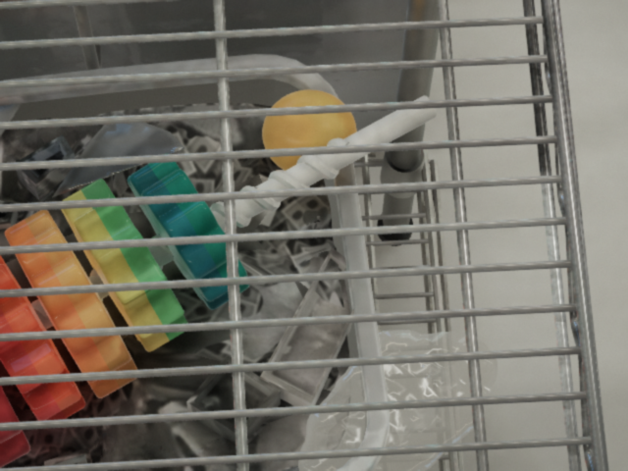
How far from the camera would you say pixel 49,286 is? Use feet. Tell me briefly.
Roughly 4.5 ft.
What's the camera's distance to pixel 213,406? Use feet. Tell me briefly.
The camera is 4.8 ft from pixel 213,406.
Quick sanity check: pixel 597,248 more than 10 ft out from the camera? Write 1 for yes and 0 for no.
0
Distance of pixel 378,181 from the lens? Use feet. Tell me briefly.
6.0 ft, roughly.
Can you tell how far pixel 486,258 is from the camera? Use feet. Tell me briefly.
Roughly 5.9 ft.
